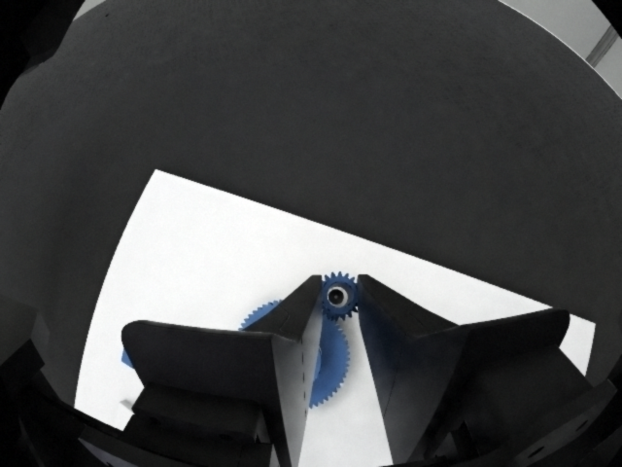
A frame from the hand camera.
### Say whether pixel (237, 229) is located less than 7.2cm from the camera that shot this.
No

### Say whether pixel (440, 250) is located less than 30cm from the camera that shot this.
Yes

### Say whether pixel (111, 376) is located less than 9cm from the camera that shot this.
No

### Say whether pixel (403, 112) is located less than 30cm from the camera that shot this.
Yes

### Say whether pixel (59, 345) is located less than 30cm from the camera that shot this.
Yes

